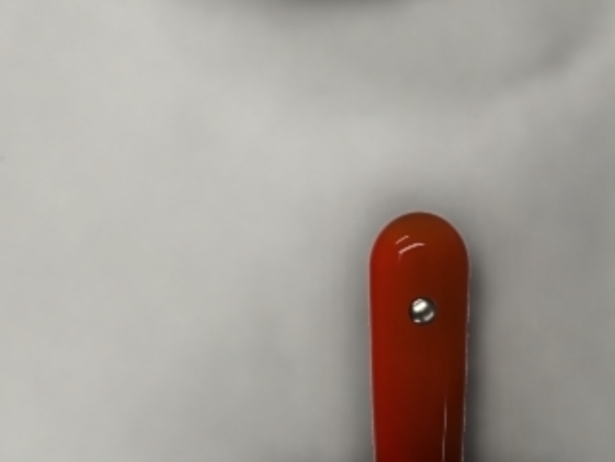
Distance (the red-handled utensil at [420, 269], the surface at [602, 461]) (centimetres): 5.5
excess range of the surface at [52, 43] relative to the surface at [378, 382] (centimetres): 2.0
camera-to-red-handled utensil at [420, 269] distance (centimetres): 12.7
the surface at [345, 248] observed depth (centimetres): 14.1
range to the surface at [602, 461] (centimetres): 13.5
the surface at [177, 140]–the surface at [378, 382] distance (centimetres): 6.0
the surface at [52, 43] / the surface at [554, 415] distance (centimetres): 12.6
